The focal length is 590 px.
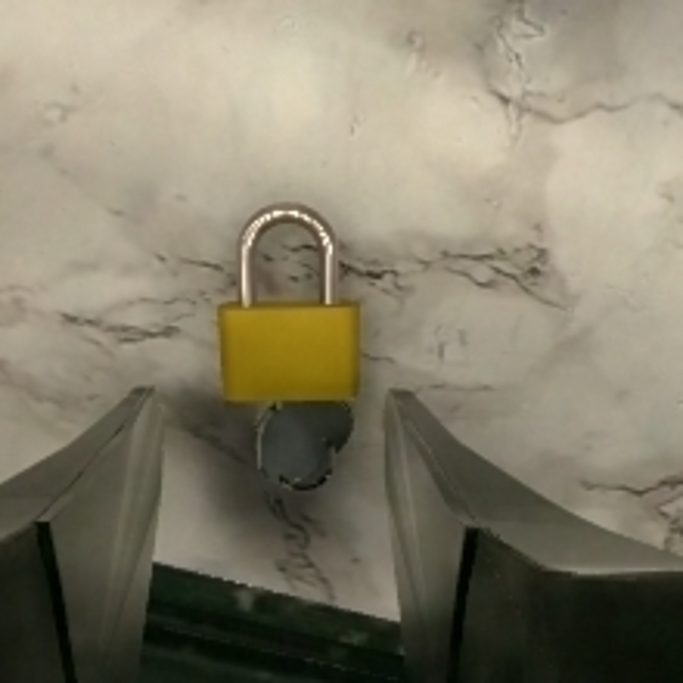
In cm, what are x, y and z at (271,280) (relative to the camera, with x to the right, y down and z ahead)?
(-1.9, -1.4, 15.4)

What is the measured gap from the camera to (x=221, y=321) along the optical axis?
14.5cm

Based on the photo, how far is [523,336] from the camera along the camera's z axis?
0.16 m

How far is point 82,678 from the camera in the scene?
82mm

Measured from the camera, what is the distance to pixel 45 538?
74mm

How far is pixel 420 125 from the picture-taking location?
0.487ft

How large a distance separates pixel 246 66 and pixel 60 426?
0.345 ft

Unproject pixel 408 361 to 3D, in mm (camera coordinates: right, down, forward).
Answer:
(17, 7, 161)

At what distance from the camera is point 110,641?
9.6cm

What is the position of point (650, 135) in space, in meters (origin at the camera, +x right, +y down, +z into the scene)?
(0.072, -0.047, 0.153)

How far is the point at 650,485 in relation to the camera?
0.17 metres

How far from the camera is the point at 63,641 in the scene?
0.08m

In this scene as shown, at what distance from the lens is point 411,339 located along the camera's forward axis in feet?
0.53
